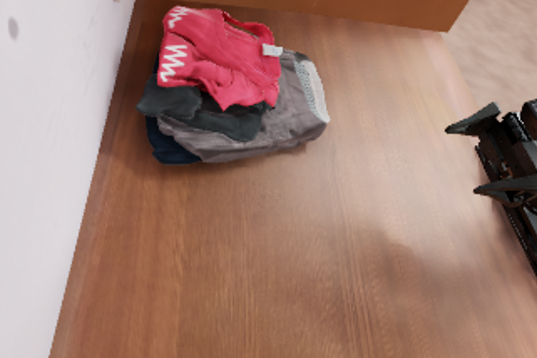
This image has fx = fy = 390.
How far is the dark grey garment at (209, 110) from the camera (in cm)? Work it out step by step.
True size ≈ 19.7 cm
Endpoints: (142, 94), (260, 123)
Size in the image = √((260 - 142)² + (123 - 94)²) = 122 px
Distance = focal length × true size / size in the image = 390 × 19.7 / 122 = 63.0 cm
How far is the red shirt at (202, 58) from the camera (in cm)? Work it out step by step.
True size ≈ 20.9 cm
Endpoints: (159, 54), (279, 66)
Size in the image = √((279 - 159)² + (66 - 54)²) = 121 px
Distance = focal length × true size / size in the image = 390 × 20.9 / 121 = 67.4 cm
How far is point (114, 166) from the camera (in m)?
0.63
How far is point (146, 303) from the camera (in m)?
0.52
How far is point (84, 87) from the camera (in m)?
0.54
